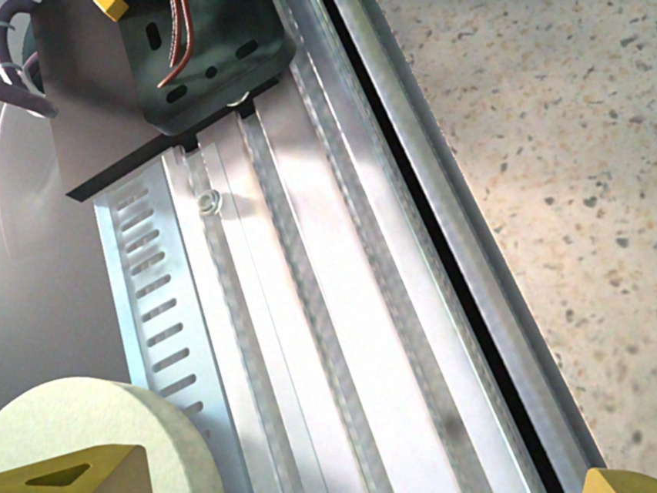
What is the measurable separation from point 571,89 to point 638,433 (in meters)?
0.11

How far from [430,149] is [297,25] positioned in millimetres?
79

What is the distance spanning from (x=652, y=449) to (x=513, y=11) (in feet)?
0.52

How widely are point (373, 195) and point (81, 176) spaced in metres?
0.14

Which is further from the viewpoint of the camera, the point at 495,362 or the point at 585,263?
the point at 495,362

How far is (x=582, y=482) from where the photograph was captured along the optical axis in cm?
21.9

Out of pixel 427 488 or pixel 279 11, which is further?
pixel 279 11

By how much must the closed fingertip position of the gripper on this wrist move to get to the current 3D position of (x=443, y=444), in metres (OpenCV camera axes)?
(0.032, 0.030, 0.124)

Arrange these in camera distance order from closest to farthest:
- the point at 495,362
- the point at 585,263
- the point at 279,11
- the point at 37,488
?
the point at 37,488, the point at 585,263, the point at 279,11, the point at 495,362

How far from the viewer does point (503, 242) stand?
0.751ft

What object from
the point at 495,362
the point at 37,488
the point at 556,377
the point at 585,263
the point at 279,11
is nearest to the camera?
the point at 37,488

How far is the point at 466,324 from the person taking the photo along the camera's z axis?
0.25 meters

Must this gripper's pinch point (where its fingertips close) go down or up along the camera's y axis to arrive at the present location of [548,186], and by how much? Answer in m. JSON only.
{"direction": "up", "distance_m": 0.053}

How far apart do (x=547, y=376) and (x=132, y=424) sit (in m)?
0.15

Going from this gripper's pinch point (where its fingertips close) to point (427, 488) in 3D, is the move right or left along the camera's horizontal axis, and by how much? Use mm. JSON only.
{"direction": "right", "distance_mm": 27}

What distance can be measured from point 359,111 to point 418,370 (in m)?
0.10

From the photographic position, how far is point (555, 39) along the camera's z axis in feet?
0.79

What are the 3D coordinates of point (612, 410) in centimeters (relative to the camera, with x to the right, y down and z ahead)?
(8.3, 4.8, 20.0)

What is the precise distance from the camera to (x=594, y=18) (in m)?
0.24

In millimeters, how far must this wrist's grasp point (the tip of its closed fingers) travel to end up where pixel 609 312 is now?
141

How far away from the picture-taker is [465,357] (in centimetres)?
22.3

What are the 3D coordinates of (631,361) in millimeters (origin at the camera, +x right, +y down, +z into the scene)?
(90, 34, 202)

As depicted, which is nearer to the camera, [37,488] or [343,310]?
[37,488]

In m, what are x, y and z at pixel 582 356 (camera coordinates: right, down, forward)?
(0.077, 0.033, 0.208)

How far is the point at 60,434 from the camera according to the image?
25.6 centimetres

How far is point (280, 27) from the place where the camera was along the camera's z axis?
268 mm

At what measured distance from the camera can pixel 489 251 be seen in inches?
10.35
